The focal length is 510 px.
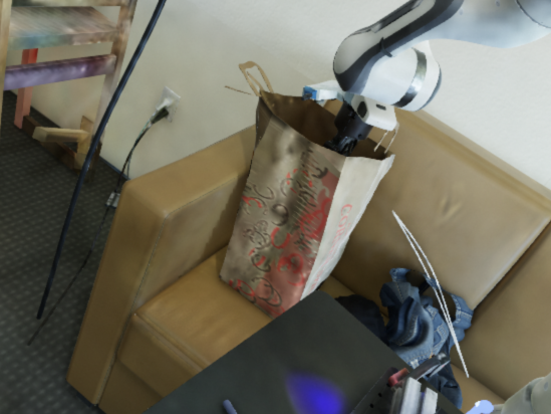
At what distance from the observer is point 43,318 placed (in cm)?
137.2

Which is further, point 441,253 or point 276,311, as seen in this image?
point 441,253

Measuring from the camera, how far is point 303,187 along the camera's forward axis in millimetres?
992

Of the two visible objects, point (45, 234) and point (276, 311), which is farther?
point (45, 234)

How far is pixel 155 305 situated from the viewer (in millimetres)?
1004

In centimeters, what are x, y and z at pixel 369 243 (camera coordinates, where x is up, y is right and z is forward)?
(-9.2, 23.4, 125.9)

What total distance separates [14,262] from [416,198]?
1150 mm

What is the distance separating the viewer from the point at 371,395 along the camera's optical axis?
0.64 metres

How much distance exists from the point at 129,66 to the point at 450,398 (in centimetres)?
100.1

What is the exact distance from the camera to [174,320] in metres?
0.99

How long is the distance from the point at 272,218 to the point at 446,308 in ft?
1.59

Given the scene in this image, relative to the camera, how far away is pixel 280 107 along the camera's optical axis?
43.02 inches

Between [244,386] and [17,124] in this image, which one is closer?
[244,386]

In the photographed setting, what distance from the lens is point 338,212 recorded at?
1.01m

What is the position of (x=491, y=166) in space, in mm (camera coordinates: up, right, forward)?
(93, 500, 1196)

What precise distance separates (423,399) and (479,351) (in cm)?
68.6

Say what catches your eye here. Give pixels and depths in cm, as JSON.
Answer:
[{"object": "brown bag", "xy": [287, 217], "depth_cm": 102.2}]

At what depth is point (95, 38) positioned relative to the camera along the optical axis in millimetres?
1512
